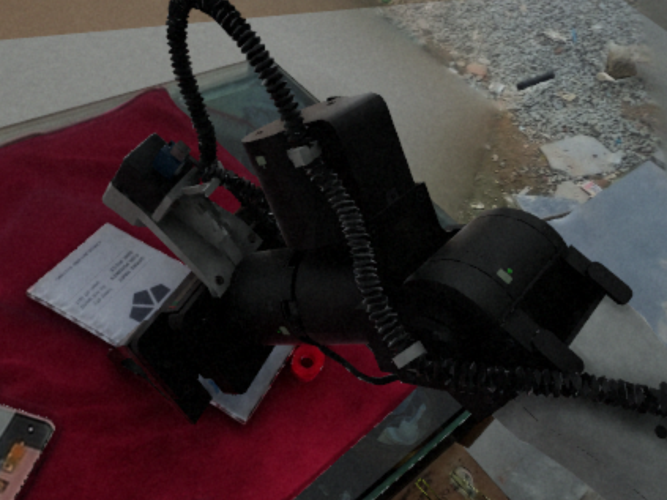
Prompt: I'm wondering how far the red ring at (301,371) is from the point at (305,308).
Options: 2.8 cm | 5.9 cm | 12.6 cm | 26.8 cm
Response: 12.6 cm

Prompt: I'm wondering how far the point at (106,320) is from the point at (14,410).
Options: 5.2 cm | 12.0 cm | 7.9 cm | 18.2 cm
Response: 7.9 cm

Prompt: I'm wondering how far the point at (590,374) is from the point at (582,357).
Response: 0.7 cm

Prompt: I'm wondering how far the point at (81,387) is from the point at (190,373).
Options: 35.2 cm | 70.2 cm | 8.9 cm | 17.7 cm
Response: 8.9 cm

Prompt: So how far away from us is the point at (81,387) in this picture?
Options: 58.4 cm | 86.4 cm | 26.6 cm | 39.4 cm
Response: 39.4 cm

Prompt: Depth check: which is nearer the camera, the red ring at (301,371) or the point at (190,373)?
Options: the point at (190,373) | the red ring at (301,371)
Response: the point at (190,373)

